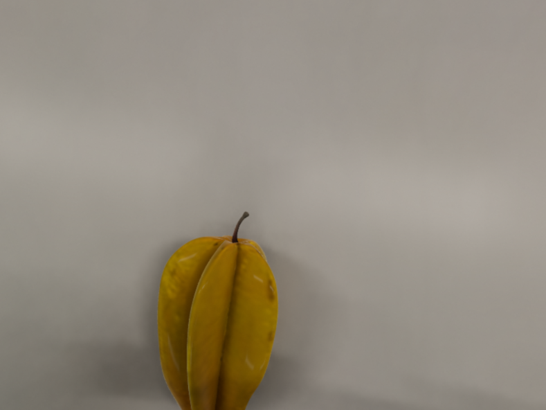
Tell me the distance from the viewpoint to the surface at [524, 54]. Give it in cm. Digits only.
22.8
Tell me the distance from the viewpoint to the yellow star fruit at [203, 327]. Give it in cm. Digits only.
13.5
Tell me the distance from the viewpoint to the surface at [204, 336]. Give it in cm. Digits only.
13.7
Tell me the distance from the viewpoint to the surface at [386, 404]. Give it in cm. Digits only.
20.6
